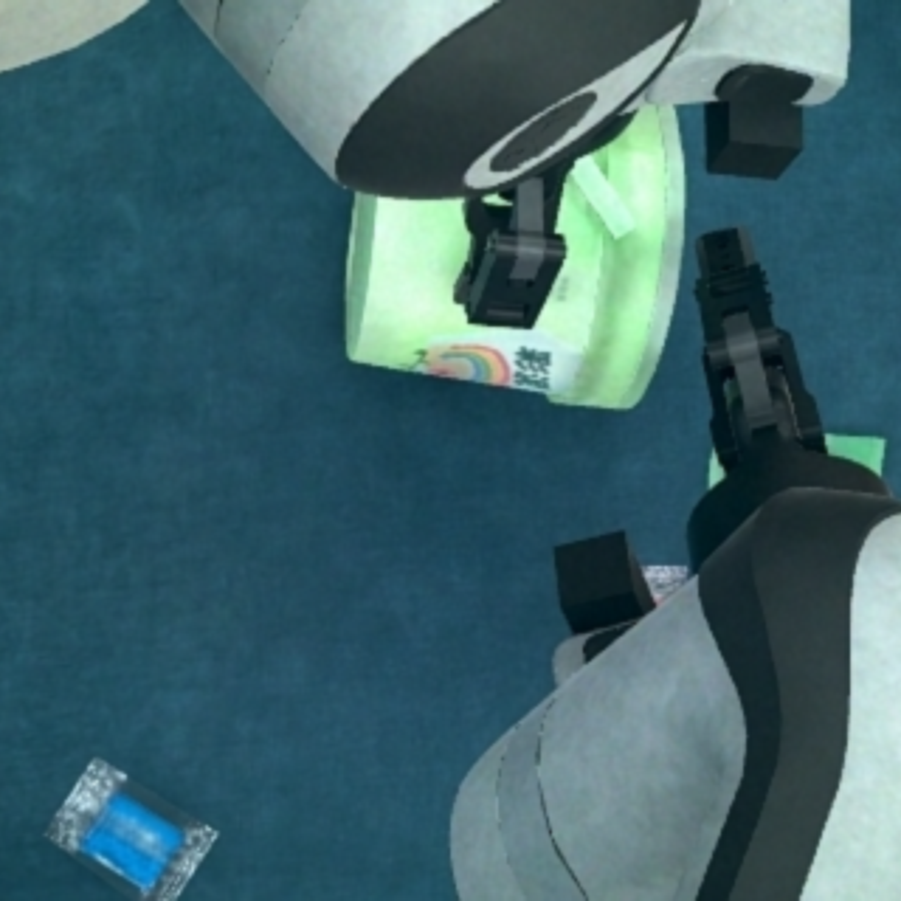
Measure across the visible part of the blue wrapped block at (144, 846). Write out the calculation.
True size ≈ 6.6 cm
Endpoints: (70, 796), (191, 877)
Apparent size = √((191 − 70)² + (877 − 796)²) = 146 px
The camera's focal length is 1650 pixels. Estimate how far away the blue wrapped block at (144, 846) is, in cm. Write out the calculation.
Depth = focal length × true size ÷ apparent size = 1650 × 6.6 ÷ 146 = 74.6 cm
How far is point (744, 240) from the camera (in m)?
0.649
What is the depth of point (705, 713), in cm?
37.7
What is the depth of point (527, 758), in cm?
43.6
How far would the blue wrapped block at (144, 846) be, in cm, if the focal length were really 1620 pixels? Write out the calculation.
Depth = focal length × true size ÷ apparent size = 1620 × 6.6 ÷ 146 = 73.2 cm
